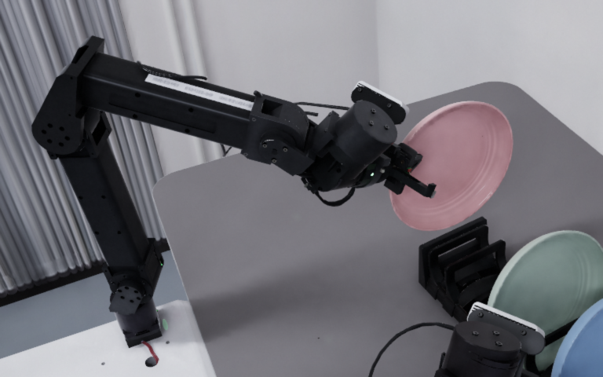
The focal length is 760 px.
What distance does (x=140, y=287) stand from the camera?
40.45 inches

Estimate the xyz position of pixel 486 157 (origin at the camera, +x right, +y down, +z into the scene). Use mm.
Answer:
(262, -44, 1081)

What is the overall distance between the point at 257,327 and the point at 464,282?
0.313m

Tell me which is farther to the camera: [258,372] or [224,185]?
[224,185]

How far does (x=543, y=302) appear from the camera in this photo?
3.242 ft

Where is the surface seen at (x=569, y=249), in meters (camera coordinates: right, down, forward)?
(0.345, 0.078, 0.979)

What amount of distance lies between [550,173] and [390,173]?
0.498 meters

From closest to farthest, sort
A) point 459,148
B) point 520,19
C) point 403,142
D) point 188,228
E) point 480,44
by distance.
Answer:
point 403,142 < point 459,148 < point 188,228 < point 520,19 < point 480,44

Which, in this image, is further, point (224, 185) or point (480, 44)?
point (480, 44)

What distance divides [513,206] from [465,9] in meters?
0.566

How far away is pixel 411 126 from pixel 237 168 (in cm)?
34.6

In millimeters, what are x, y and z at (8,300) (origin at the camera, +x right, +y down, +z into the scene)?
(-874, 333, 2269)

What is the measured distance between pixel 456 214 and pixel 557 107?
1.536 ft

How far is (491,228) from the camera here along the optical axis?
1.229 meters

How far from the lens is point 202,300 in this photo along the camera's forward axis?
117.9 cm

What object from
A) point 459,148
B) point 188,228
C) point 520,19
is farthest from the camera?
point 520,19

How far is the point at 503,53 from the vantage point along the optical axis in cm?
155.6

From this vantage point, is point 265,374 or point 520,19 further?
point 520,19

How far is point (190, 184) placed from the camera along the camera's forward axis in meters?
1.407

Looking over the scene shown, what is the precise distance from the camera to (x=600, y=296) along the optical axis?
1.009 meters

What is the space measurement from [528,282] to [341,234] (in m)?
0.371

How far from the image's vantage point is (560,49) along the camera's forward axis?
4.482 feet

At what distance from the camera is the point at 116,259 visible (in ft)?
3.325
